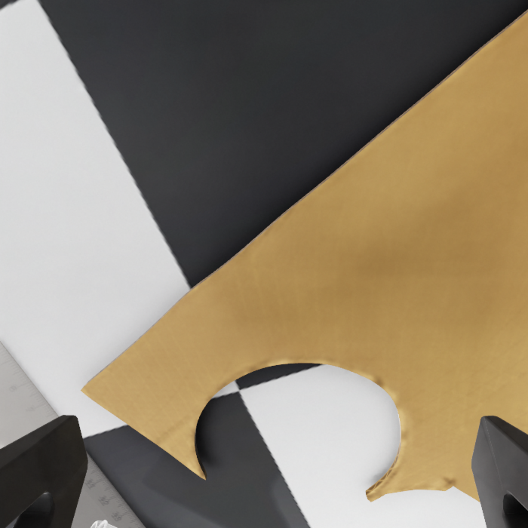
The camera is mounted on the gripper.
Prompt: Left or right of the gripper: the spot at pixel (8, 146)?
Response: Left

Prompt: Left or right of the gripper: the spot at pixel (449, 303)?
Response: Right

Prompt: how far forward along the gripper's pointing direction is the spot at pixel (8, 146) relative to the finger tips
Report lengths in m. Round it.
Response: Approx. 0.06 m

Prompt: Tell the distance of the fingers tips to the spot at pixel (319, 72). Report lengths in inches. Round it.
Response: Approx. 4 in

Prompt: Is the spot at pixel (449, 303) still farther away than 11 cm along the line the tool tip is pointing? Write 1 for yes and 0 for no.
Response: 0

